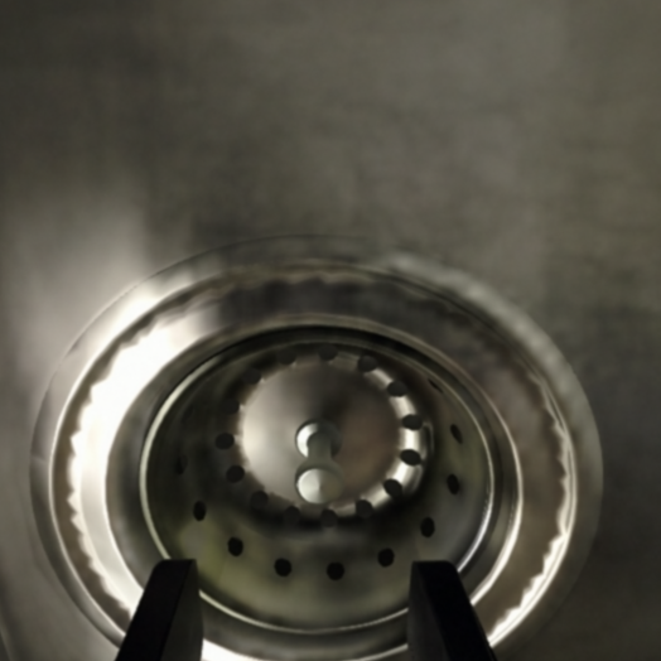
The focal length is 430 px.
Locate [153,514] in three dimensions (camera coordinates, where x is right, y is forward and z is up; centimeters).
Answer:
(-4.2, 9.8, -4.3)

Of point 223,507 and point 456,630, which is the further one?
point 223,507

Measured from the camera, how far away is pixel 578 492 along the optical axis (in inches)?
3.64

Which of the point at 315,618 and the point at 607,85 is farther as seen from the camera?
the point at 315,618

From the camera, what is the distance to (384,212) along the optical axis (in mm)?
74

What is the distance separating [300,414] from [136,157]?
0.255ft

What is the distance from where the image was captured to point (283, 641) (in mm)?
110

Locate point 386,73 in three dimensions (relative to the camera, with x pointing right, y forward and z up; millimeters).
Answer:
(9, 68, 41)

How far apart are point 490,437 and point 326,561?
0.215 ft

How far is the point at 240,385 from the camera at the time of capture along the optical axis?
0.383 feet

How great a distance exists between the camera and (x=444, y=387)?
91 mm

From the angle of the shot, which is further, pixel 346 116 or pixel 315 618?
pixel 315 618

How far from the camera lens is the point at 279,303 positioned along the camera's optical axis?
8.0 centimetres

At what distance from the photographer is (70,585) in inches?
3.79

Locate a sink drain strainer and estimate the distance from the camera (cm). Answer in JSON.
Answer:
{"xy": [328, 444], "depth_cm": 11.8}

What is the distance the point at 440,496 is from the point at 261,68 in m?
0.110

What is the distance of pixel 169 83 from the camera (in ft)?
0.219

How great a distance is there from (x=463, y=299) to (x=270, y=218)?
0.038 meters
